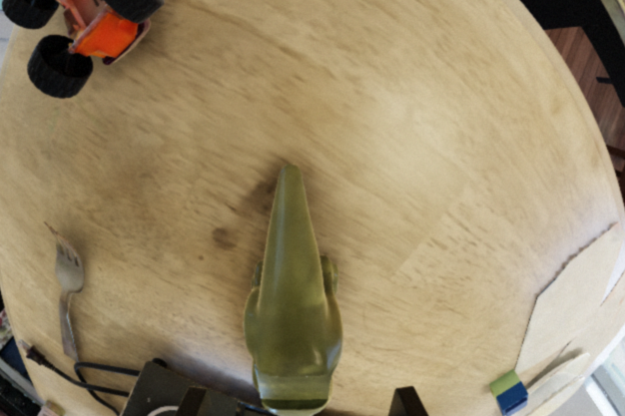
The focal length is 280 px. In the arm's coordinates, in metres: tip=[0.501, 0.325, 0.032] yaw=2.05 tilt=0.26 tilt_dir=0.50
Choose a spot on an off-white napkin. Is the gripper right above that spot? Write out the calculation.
Off-white napkin: pixel (571, 285)
Spot straight below the gripper: (300, 375)
Gap right in the image ≈ 0.245 m
Gap up in the image ≈ -0.021 m, ignoring height (the point only appears above the landing spot because of the viewpoint)
Image right, in the arm's axes = (cos(yaw), sin(yaw)) = (cos(2.05), sin(2.05)) = (-0.461, 0.887)
Image up, in the arm's axes = (-sin(yaw), cos(yaw)) = (-0.887, -0.461)
Move = gap right × image right + gap up × image up = 0.245 × (-0.461, 0.887) + (-0.021) × (-0.887, -0.461) = (-0.094, 0.227) m
Goal = tip + move = (0.501, 0.325) + (-0.094, 0.227) = (0.407, 0.552) m
Length of the move = √((-0.094)² + 0.227²) = 0.246 m
Lined up (within 0.02 m)? 0.246 ≥ 0.02, so no
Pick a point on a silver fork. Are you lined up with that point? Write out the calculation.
Silver fork: pixel (64, 273)
Spot straight below the gripper: (300, 375)
Gap right in the image ≈ -0.165 m
Gap up in the image ≈ 0.004 m
Image right, in the arm's axes = (cos(yaw), sin(yaw)) = (cos(2.05), sin(2.05)) = (-0.461, 0.887)
Image up, in the arm's axes = (-sin(yaw), cos(yaw)) = (-0.887, -0.461)
Move = gap right × image right + gap up × image up = -0.165 × (-0.461, 0.887) + 0.004 × (-0.887, -0.461) = (0.073, -0.148) m
Goal = tip + move = (0.501, 0.325) + (0.073, -0.148) = (0.574, 0.177) m
Length of the move = √(0.073² + (-0.148)²) = 0.165 m
Lined up (within 0.02 m)? 0.165 ≥ 0.02, so no
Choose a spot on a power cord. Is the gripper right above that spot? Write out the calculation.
Power cord: pixel (39, 356)
Spot straight below the gripper: (300, 375)
Gap right in the image ≈ -0.294 m
Gap up in the image ≈ -0.128 m, ignoring height (the point only appears above the landing spot because of the viewpoint)
Image right, in the arm's axes = (cos(yaw), sin(yaw)) = (cos(2.05), sin(2.05)) = (-0.461, 0.887)
Image up, in the arm's axes = (-sin(yaw), cos(yaw)) = (-0.887, -0.461)
Move = gap right × image right + gap up × image up = -0.294 × (-0.461, 0.887) + (-0.128) × (-0.887, -0.461) = (0.249, -0.202) m
Goal = tip + move = (0.501, 0.325) + (0.249, -0.202) = (0.750, 0.123) m
Length of the move = √(0.249² + (-0.202)²) = 0.321 m
Lined up (within 0.02 m)? 0.321 ≥ 0.02, so no
